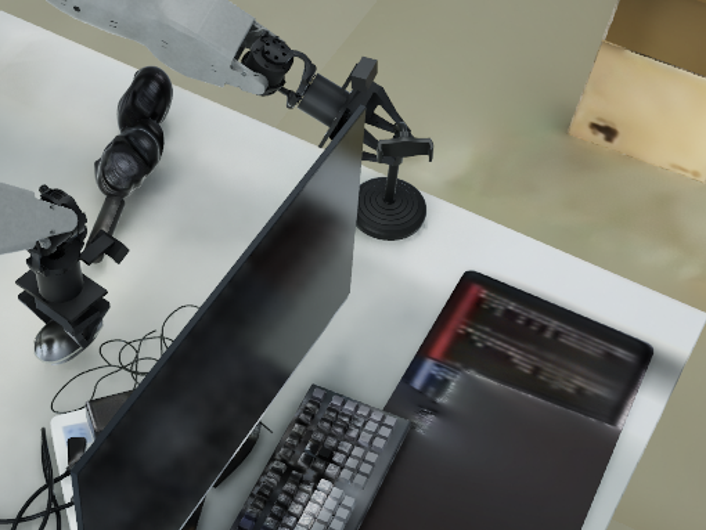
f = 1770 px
farther of the black desk stand located at (379, 204) and the monitor located at (227, 343): black desk stand
lens-to-spot at (14, 429) distance (metres): 2.30
lens-to-spot at (299, 415) distance (metres): 2.33
line length the black desk stand located at (379, 204) to the spot at (14, 429) (metres): 0.62
the spot at (409, 342) minus the spot at (224, 388) depth (metres): 0.37
depth order the spot at (154, 51) vs the spot at (4, 191) - farther: spot at (154, 51)
camera depth of the spot at (371, 465) (metres): 2.28
real distance the spot at (4, 191) to the monitor located at (227, 343) (metres): 0.33
